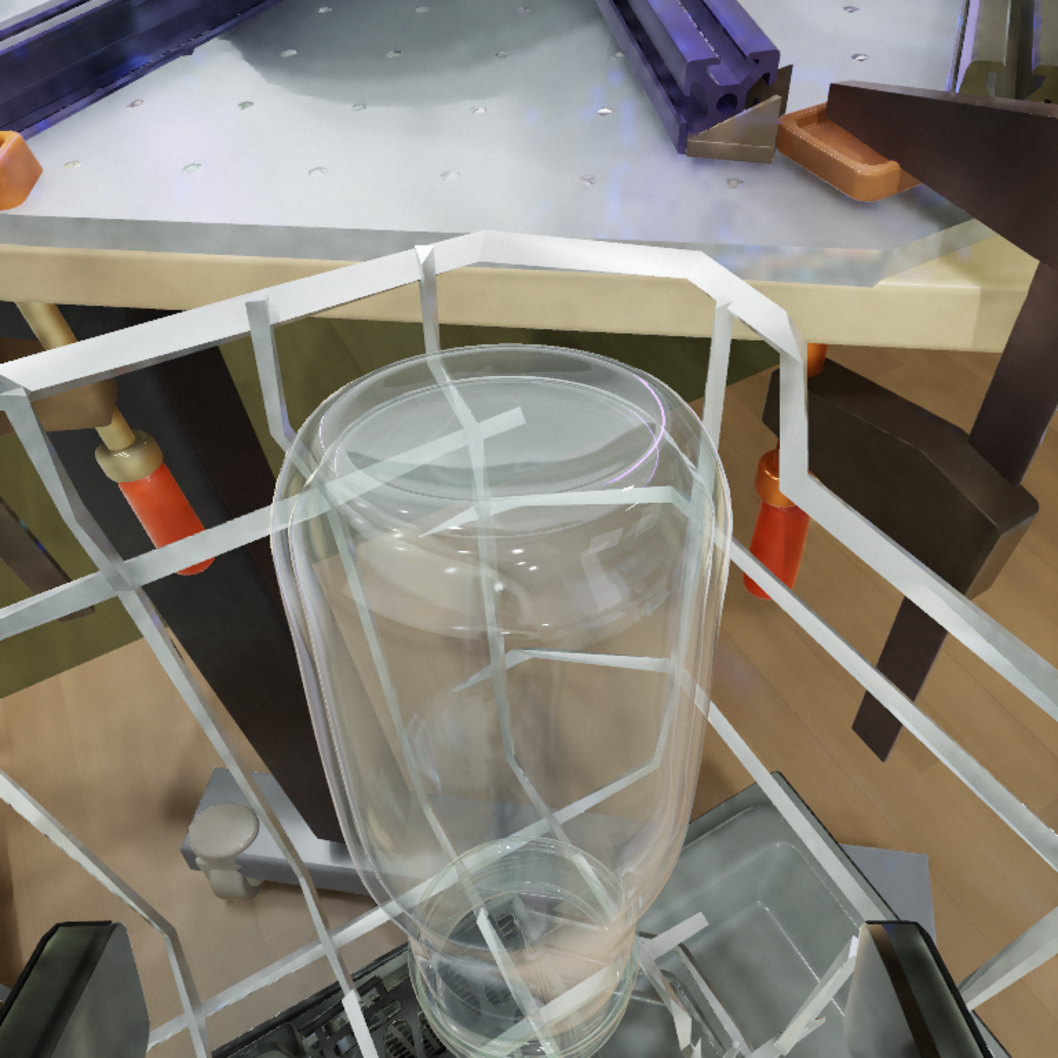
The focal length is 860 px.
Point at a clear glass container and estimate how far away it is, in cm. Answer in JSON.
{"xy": [482, 803], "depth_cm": 13.2}
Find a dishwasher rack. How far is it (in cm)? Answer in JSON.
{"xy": [718, 1046], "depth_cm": 42.0}
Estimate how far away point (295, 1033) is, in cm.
37.3
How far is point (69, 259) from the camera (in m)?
0.247
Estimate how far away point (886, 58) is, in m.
0.273
